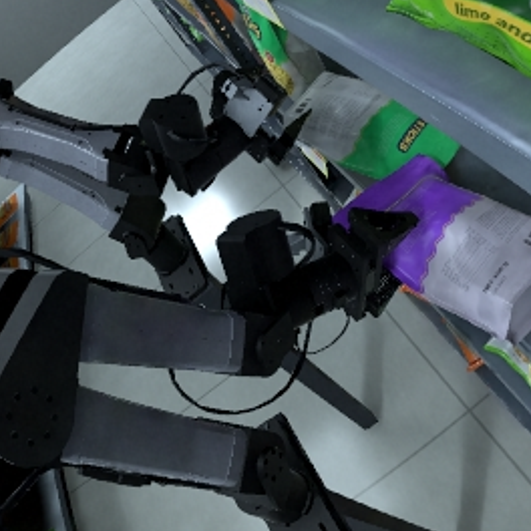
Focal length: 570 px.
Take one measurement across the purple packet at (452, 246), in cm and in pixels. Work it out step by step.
Physical size ≈ 13.8 cm
Endpoints: (423, 297), (483, 195)
Apparent size = √((483 − 423)² + (297 − 195)²) = 118 px
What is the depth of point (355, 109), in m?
0.84
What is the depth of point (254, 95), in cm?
67.5
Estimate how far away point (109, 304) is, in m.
0.36
